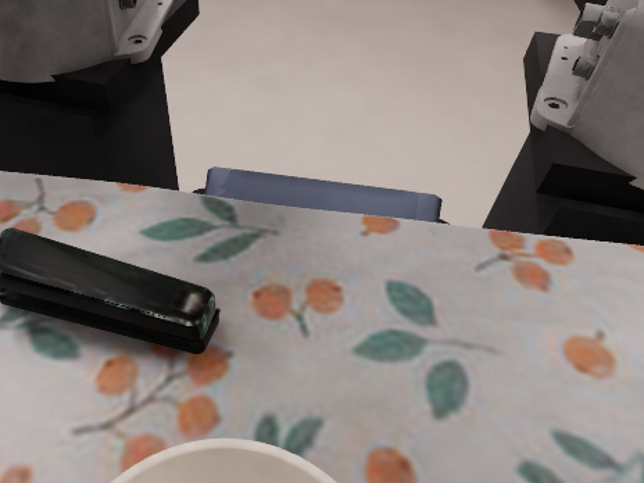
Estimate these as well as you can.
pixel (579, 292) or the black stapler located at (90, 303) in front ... black stapler located at (90, 303)
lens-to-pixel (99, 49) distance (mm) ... 392
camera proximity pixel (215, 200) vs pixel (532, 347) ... pixel (532, 347)
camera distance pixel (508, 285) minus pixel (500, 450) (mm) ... 71
